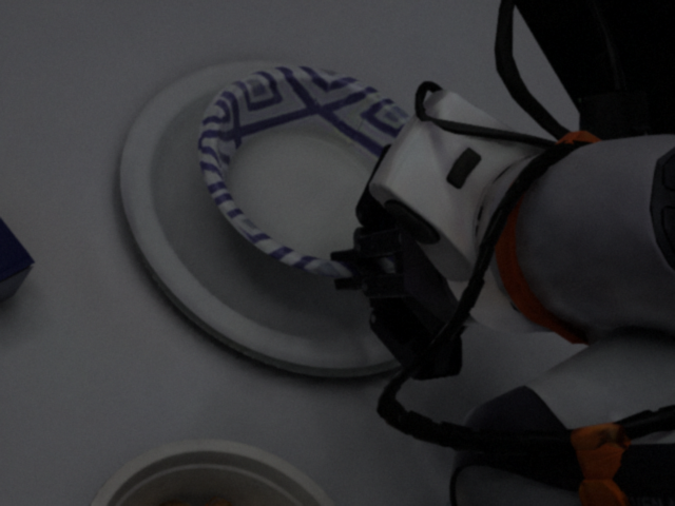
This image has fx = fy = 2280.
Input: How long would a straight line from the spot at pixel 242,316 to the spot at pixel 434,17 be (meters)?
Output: 0.31
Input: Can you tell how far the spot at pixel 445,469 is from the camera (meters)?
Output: 1.32
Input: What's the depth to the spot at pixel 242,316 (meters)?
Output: 1.31
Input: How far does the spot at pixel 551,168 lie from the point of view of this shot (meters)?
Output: 1.07
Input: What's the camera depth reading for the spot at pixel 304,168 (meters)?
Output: 1.37
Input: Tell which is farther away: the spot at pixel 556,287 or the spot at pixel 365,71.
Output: spot at pixel 365,71
